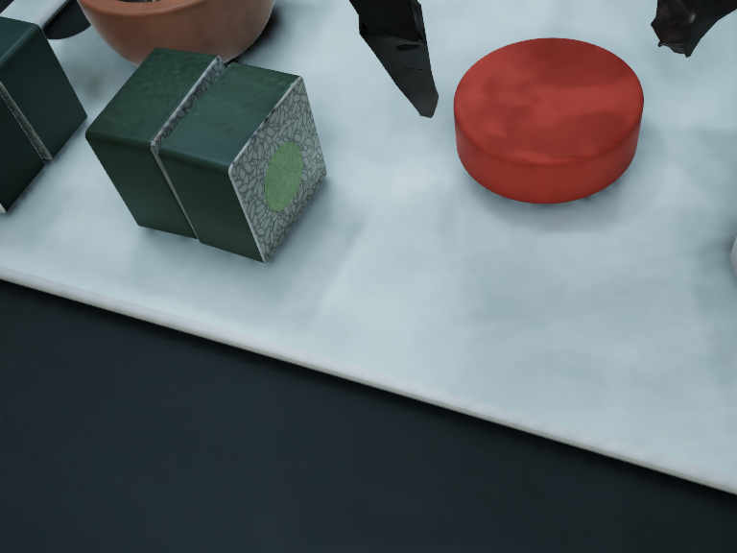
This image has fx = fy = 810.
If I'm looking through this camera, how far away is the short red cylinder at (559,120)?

21 cm

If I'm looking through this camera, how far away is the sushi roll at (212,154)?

19 cm

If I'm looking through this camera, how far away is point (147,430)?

20 cm

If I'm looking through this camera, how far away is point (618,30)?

26 cm

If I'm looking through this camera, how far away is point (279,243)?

22 cm

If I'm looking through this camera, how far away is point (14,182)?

24 cm

